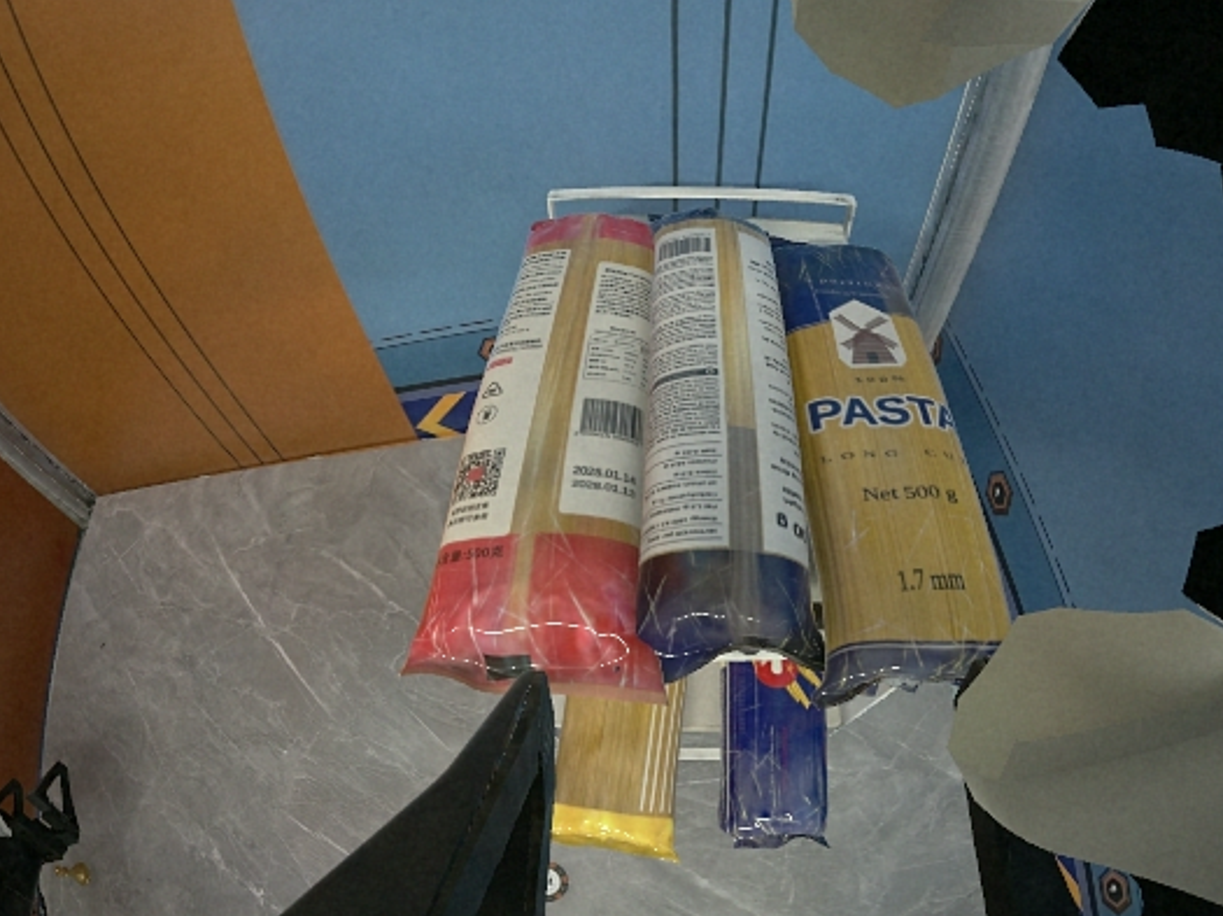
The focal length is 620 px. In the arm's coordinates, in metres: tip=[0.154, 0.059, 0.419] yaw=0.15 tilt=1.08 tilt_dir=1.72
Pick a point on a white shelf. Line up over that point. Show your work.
White shelf: pixel (779, 229)
Going straight down, the gripper lands at: (688, 805)
Offset right in the picture: about 0.054 m
Offset up in the picture: about 0.324 m
Picture right, in the arm's axes = (cos(yaw), sin(yaw)) = (cos(0.15), sin(0.15)) = (0.989, 0.149)
Picture up, in the arm's axes = (-sin(yaw), cos(yaw)) = (-0.149, 0.989)
Move = offset right * picture right + offset up * picture up = 0.054 * (0.989, 0.149) + 0.324 * (-0.149, 0.989) = (0.005, 0.328) m
New position = tip + move = (0.154, 0.059) + (0.005, 0.328) = (0.159, 0.387) m
Length of the move = sqrt(0.005^2 + 0.328^2) = 0.328 m
Already lined up (within 0.02 m)? 0.328 >= 0.02, so no
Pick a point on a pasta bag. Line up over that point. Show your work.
Pasta bag: pixel (557, 476)
Going straight down, the gripper lands at: (688, 805)
Offset right in the picture: about -0.058 m
Offset up in the picture: about 0.096 m
Picture right, in the arm's axes = (cos(yaw), sin(yaw)) = (cos(0.15), sin(0.15)) = (0.989, 0.149)
Picture up, in the arm's axes = (-sin(yaw), cos(yaw)) = (-0.149, 0.989)
Move = offset right * picture right + offset up * picture up = -0.058 * (0.989, 0.149) + 0.096 * (-0.149, 0.989) = (-0.072, 0.086) m
New position = tip + move = (0.154, 0.059) + (-0.072, 0.086) = (0.082, 0.145) m
Length of the move = sqrt((-0.072)^2 + 0.086^2) = 0.112 m
Already lined up (within 0.02 m)? 0.112 >= 0.02, so no
